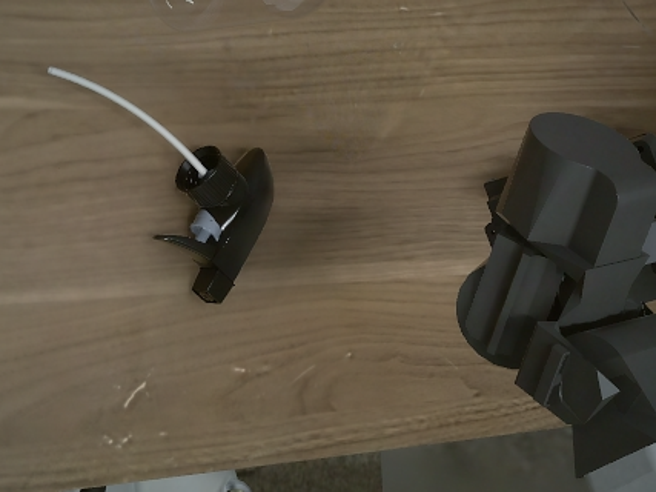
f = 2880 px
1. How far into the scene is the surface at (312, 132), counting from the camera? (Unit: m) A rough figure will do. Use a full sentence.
The distance between the camera and the surface at (312, 132) comes out to 1.7 metres.
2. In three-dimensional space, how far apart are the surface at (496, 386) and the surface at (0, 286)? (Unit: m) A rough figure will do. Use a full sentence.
The vector from the surface at (496, 386) to the surface at (0, 286) has a length of 0.4 metres.
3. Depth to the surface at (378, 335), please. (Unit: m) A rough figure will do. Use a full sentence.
The camera sees the surface at (378, 335) at a depth of 1.8 metres.
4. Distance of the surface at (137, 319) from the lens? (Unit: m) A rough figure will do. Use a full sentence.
The camera is separated from the surface at (137, 319) by 1.6 metres.
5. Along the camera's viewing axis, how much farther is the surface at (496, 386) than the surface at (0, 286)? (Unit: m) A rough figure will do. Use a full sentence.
The depth gap between the surface at (0, 286) and the farther surface at (496, 386) is 0.3 metres.
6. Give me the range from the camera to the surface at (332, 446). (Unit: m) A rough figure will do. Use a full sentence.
The depth of the surface at (332, 446) is 1.7 metres.
